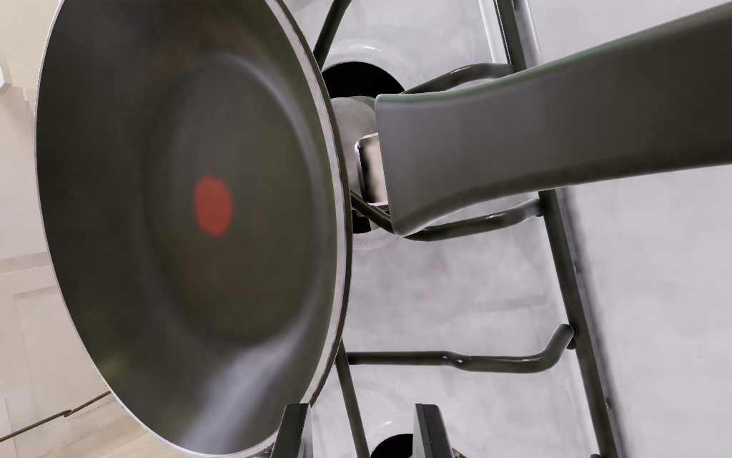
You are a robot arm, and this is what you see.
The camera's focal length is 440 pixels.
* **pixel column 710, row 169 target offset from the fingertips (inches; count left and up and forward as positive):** (-4.7, +2.5, +2.0)
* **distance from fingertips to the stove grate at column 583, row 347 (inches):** 4.4
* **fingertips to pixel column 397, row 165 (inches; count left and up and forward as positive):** (-0.4, +2.6, +1.5)
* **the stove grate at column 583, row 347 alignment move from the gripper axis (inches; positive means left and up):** (-3.6, -0.4)
